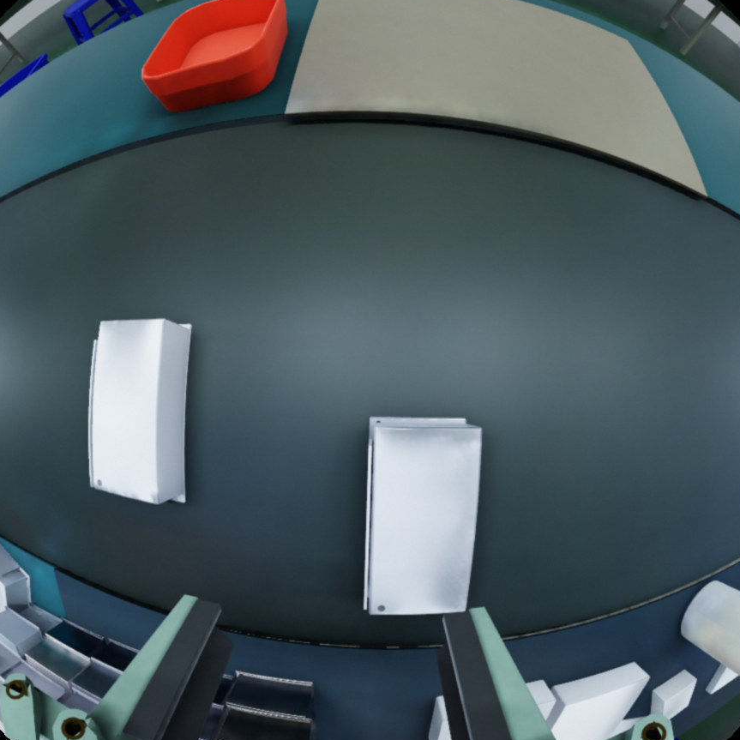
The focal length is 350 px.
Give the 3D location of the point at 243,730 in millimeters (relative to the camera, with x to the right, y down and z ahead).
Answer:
(-71, 203, 115)

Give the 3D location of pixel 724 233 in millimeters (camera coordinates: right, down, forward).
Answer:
(352, -137, 205)

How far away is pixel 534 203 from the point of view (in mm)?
203

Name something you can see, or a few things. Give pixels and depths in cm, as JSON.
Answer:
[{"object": "beige sheet", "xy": [481, 75], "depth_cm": 20.1}, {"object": "off-white bottle", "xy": [701, 594], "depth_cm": 15.6}, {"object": "red tray", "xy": [219, 55], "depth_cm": 20.4}]

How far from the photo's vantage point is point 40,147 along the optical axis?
209 millimetres

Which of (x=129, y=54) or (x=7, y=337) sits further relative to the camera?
(x=129, y=54)

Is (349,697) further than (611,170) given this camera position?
No

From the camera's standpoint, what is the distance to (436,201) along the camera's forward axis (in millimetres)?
203

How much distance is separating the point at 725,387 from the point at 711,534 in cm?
12.9

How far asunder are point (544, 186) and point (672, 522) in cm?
27.0

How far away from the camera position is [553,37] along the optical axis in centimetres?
21.1

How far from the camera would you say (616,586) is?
0.18 metres

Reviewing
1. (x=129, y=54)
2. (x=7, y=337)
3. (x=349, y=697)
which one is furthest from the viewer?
(x=129, y=54)

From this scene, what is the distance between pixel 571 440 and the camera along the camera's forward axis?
0.620ft

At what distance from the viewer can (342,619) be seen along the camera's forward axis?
0.589ft

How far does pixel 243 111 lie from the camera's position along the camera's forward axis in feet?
0.67

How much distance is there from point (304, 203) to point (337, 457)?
0.15 metres

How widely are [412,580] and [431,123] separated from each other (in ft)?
0.95
